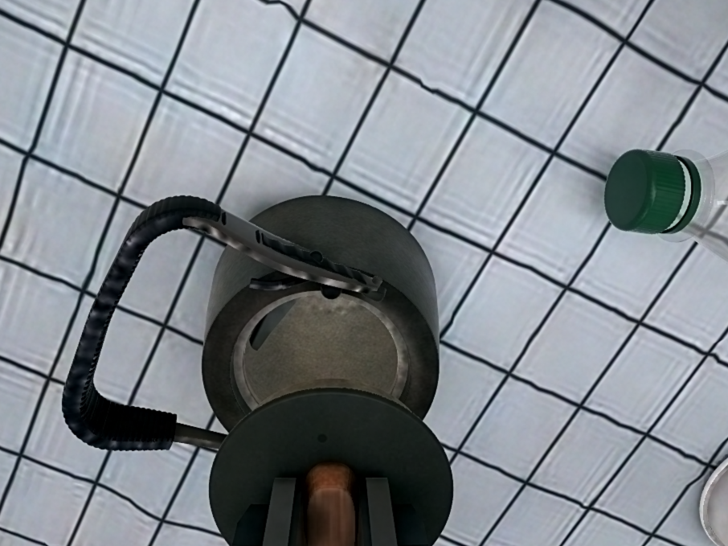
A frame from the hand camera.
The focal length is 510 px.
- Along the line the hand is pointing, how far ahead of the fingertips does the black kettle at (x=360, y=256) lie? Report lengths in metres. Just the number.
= 0.065
